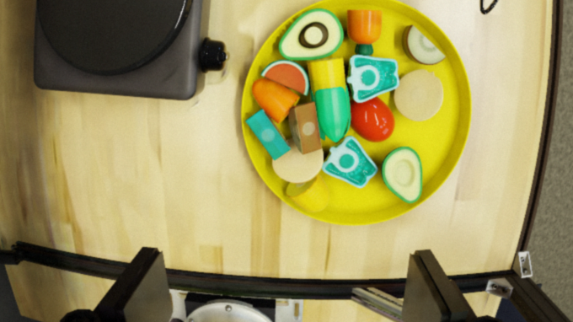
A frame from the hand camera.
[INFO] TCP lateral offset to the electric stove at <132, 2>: left 15 cm
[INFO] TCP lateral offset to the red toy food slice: left 1 cm
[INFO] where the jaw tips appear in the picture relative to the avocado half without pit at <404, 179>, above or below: below
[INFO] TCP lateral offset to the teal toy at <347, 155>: right 5 cm
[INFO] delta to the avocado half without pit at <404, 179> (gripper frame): right 12 cm, down 5 cm, forward 26 cm
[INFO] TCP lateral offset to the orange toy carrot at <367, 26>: right 7 cm
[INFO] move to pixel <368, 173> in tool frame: right 8 cm, down 5 cm, forward 26 cm
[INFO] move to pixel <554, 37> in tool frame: right 32 cm, up 11 cm, forward 29 cm
